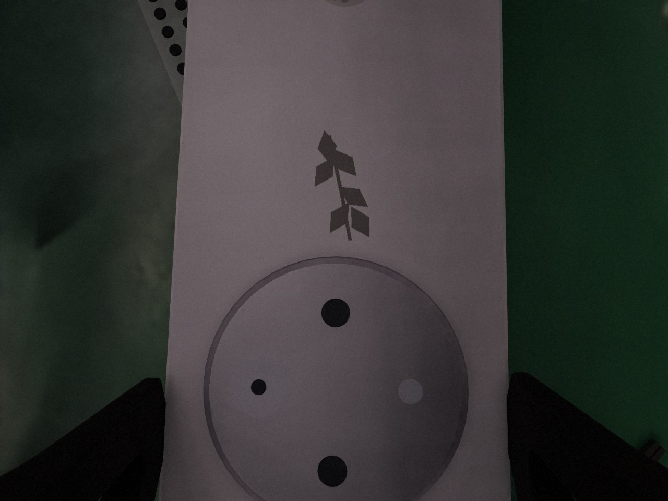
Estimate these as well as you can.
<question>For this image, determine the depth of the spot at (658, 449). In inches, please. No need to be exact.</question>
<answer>8 inches</answer>
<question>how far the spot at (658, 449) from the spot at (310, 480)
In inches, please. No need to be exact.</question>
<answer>6 inches</answer>
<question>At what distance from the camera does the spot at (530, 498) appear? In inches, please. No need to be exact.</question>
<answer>4 inches</answer>
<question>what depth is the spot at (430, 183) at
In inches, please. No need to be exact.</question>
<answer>5 inches</answer>
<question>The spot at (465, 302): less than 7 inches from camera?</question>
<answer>yes</answer>
